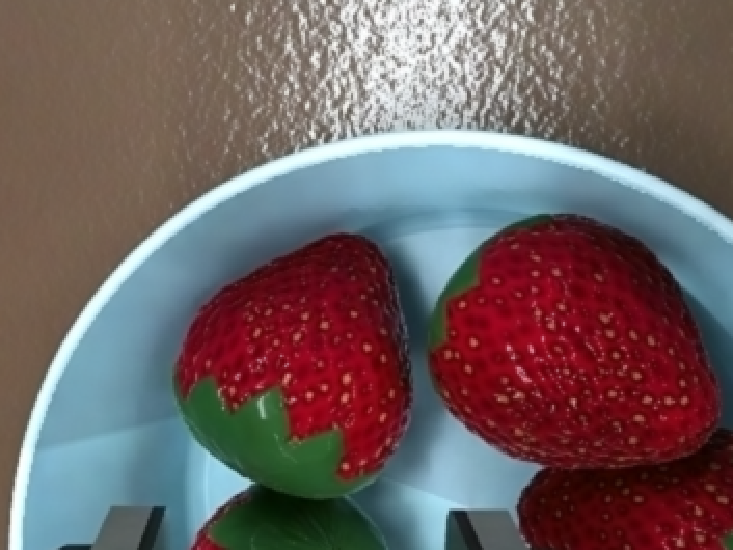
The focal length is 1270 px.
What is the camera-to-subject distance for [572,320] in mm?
162

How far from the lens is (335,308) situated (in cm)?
17.7

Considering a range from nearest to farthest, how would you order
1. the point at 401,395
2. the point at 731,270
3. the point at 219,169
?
the point at 731,270 → the point at 401,395 → the point at 219,169

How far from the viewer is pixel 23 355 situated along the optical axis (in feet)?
0.72

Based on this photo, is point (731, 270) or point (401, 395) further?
point (401, 395)

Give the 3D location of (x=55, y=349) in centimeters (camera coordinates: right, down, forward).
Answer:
(-5.4, 1.3, 21.9)

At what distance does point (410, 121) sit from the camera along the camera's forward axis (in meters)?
0.20

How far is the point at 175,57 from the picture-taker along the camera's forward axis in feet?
0.69

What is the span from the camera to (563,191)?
0.550 feet

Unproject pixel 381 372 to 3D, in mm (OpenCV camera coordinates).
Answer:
(2, 13, 176)

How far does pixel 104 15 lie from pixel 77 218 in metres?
0.04

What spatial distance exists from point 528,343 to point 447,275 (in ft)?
0.12

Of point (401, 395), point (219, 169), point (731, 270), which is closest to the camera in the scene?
point (731, 270)

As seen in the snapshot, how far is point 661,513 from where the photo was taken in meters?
0.17

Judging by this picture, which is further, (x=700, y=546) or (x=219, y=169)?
(x=219, y=169)

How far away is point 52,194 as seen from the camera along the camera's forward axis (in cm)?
21.6

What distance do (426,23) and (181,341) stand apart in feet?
0.20

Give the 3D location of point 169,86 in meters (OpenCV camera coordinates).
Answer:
(-0.033, -0.031, 0.210)

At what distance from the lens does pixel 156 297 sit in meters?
0.17

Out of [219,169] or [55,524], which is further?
[219,169]

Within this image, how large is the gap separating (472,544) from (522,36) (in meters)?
0.09

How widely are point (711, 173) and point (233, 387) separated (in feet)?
0.26
